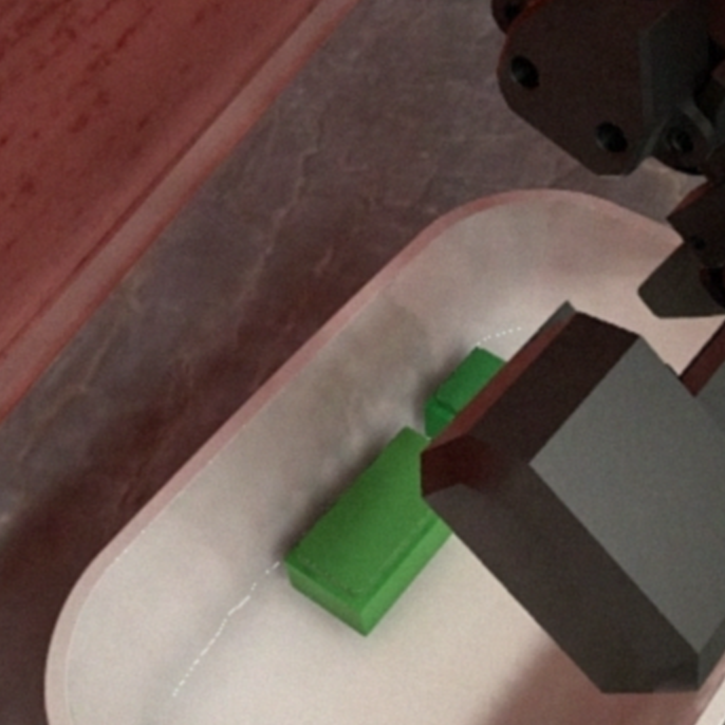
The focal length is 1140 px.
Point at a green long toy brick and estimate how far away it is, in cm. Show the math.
Pixel: (394, 537)
Edges: (342, 496), (423, 568)
Span in pixels = √((423 - 342)² + (568 - 496)²) = 108 px
Physical span ≈ 3.6 cm
Distance from the camera = focal length × physical span / span in pixels = 1140 × 3.6 / 108 = 38.0 cm
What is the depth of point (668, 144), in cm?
19.0
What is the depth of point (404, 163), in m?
0.485
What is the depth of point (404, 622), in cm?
37.1
